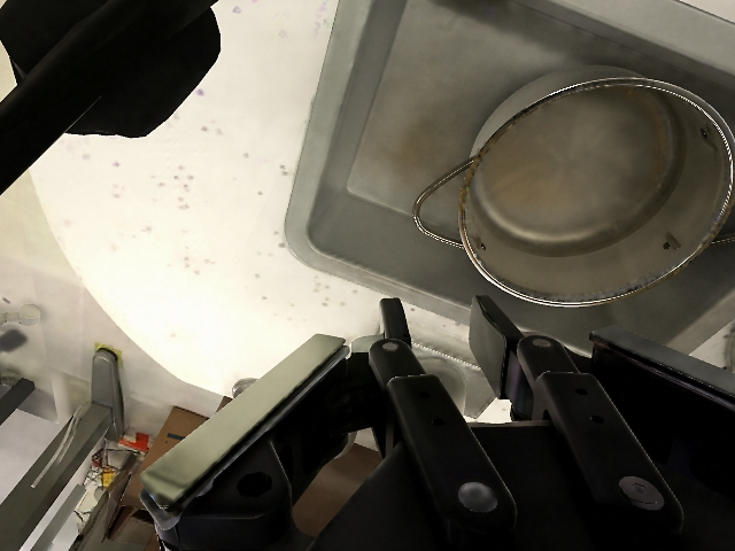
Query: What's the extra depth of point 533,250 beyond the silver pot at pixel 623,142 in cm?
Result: 4.1 centimetres
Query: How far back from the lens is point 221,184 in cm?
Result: 25.6 centimetres
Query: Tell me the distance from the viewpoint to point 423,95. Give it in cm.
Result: 27.1 centimetres
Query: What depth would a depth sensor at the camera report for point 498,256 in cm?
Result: 28.8 centimetres
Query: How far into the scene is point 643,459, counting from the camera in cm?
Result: 7.7 centimetres
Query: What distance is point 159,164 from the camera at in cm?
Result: 25.5 centimetres
